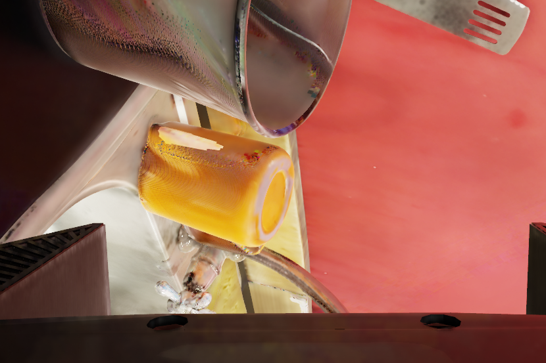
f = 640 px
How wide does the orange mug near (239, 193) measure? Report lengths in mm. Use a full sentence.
The orange mug near (239, 193) is approximately 124 millimetres in width.

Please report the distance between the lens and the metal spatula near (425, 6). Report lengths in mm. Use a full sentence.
The camera is separated from the metal spatula near (425, 6) by 428 millimetres.

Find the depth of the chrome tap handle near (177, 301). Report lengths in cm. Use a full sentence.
The camera is separated from the chrome tap handle near (177, 301) by 55.5 centimetres.

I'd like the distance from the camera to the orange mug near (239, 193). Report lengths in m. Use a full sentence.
The orange mug near (239, 193) has a depth from the camera of 0.471 metres.

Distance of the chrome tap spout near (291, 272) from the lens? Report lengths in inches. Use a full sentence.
In camera coordinates, the chrome tap spout near (291, 272) has a depth of 22.3 inches.

